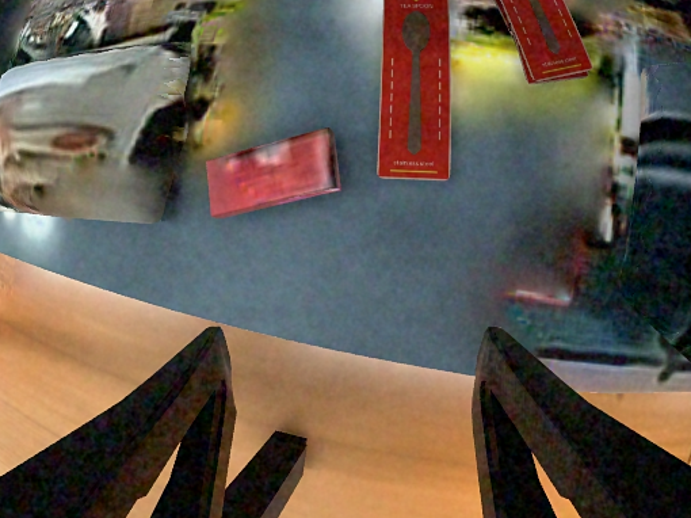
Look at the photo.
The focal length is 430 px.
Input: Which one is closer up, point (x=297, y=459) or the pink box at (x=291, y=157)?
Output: The pink box at (x=291, y=157).
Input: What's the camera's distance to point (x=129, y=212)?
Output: Around 0.258 meters.
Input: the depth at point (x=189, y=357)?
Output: Around 0.080 meters.
